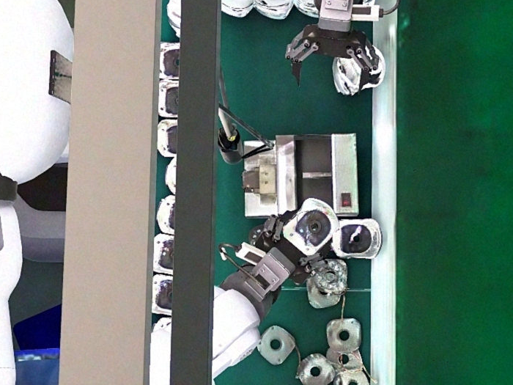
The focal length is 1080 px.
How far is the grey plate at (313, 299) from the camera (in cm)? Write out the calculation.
Physical size ≈ 5.4 cm
Opposite edges: (307, 287), (333, 305)
Size in the image = sqrt((333 - 307)^2 + (305 - 287)^2) = 32 px
Depth = focal length * physical size / size in the image = 1080 * 5.4 / 32 = 182.2 cm
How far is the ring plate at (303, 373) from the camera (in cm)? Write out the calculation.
Physical size ≈ 5.9 cm
Opposite edges: (301, 381), (329, 362)
Size in the image = sqrt((329 - 301)^2 + (381 - 362)^2) = 34 px
Depth = focal length * physical size / size in the image = 1080 * 5.9 / 34 = 187.4 cm
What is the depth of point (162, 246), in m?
1.888
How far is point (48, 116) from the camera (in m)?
1.418
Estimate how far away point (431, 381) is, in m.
1.832
